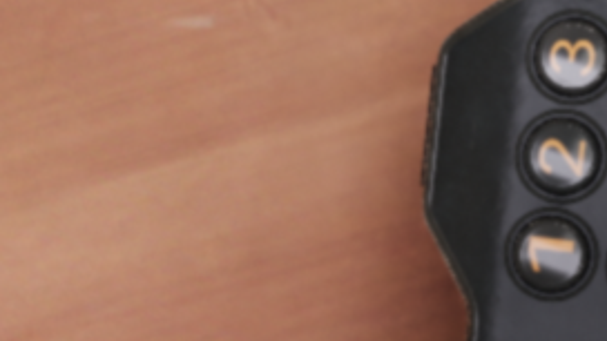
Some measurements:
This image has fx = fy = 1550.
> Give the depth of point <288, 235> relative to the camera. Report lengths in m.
Looks like 0.257 m.
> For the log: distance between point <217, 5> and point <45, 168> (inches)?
Approximately 1.6 in.
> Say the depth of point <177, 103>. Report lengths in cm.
25.7 cm, roughly.
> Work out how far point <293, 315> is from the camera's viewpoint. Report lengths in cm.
The camera is 25.7 cm from point <293, 315>.
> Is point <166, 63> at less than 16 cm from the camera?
no
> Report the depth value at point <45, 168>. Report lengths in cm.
Its depth is about 26.0 cm.
